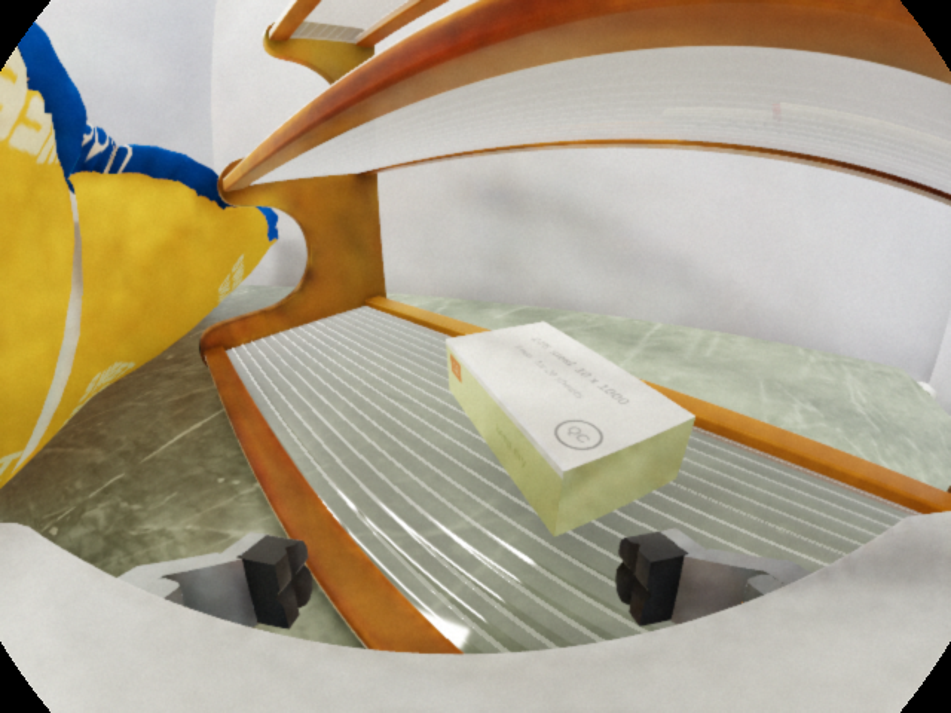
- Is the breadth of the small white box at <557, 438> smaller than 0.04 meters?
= No.
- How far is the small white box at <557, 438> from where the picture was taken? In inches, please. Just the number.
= 4.5
